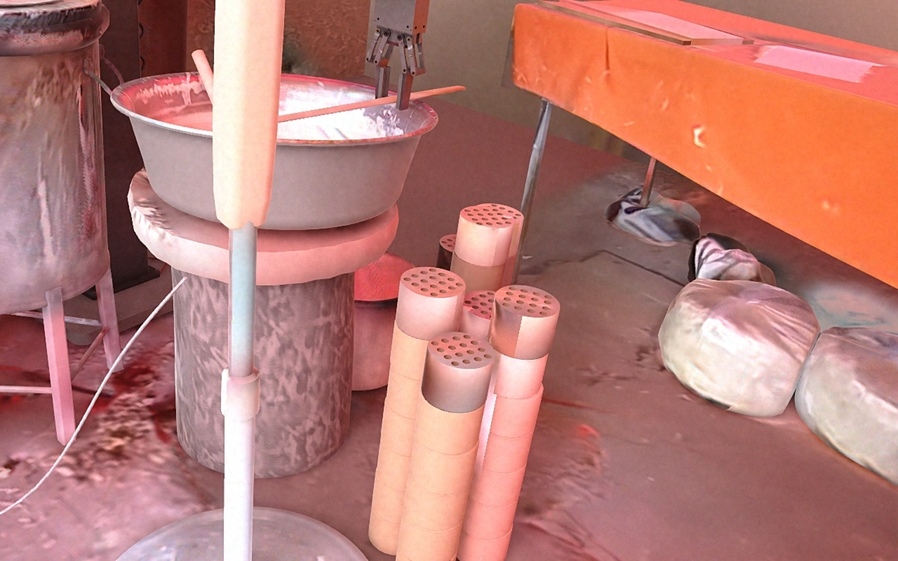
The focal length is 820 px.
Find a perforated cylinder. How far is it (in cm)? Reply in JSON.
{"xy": [464, 371], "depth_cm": 114.7}
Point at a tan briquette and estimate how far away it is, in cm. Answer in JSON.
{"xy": [429, 517], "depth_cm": 127.4}
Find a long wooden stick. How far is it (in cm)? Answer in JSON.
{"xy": [349, 108], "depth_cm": 130.3}
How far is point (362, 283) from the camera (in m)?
1.98
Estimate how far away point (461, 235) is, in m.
1.46
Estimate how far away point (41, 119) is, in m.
1.29
